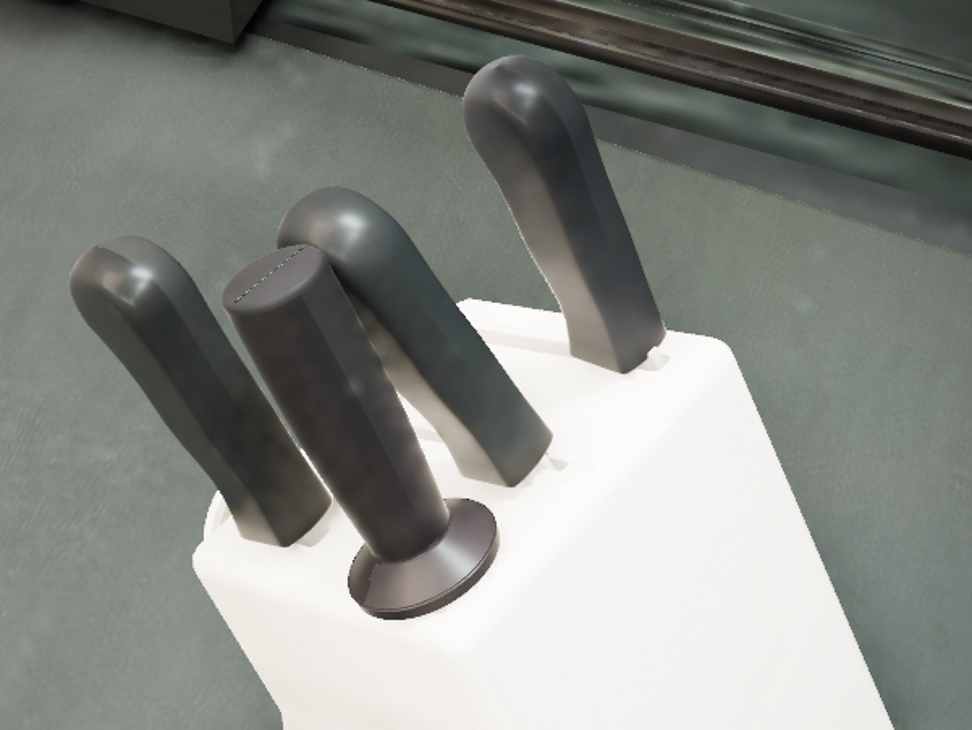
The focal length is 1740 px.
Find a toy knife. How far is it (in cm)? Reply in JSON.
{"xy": [144, 313], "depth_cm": 25.0}
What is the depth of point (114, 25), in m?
0.498
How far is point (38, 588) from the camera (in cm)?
38.4
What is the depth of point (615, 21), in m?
0.503
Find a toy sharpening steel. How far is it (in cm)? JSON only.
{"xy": [303, 318], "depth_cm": 22.6}
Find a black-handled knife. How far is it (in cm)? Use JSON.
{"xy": [571, 237], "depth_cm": 26.3}
